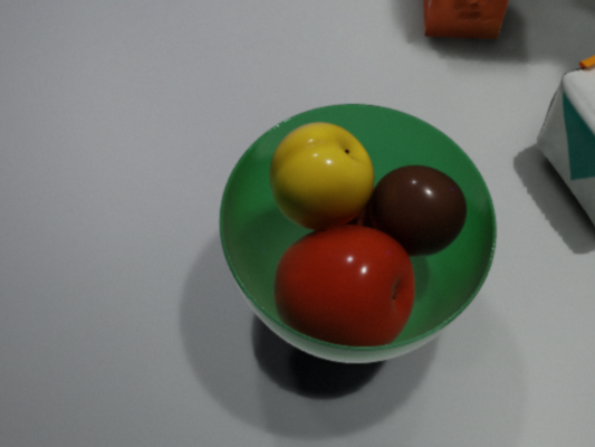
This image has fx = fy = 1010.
Prompt: Give me the depth of the yellow toy peach at <310, 171>. Measure in centimetres. No need to be exact. Return JSON.
Response: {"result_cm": 55}

Prompt: Now determine: the dark brown plum at <430, 228> or point <169, 108>, which is farther from the camera? Return JSON.
Response: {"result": "point <169, 108>"}

Prompt: Ranking point <250, 401> and point <48, 116> by distance from the camera, which comes out farther? Return JSON.
Response: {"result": "point <48, 116>"}

Prompt: checking depth order, point <314, 240> or point <239, 93> nearer the camera? Return JSON.
Response: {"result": "point <314, 240>"}

Prompt: Determine whether point <309, 277> is located at a distance greater than 26 cm from the camera. Return JSON.
Response: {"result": true}

Prompt: quick q: point <489, 402> under 30 cm from the cam? Return JSON.
Response: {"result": false}

Prompt: how far is the dark brown plum at <430, 228> from point <309, 277> in real life
Measure in centimetres. No need to be exact. Return JSON.
Response: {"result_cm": 7}

